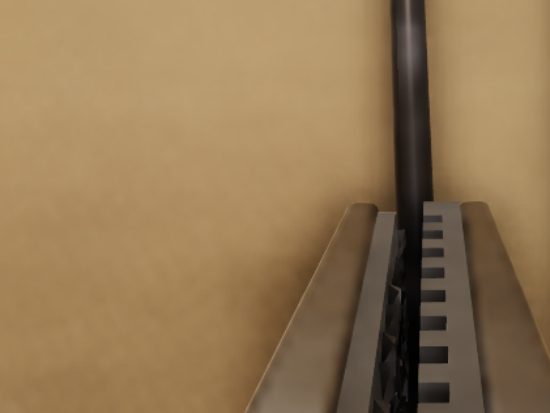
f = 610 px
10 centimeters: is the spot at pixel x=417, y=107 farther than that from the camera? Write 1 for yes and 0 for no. 0
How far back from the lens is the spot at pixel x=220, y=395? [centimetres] 8.2 centimeters
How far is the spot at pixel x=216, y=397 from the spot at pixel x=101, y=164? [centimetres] 3.5 centimeters
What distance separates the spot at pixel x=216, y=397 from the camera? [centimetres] 8.2 centimeters
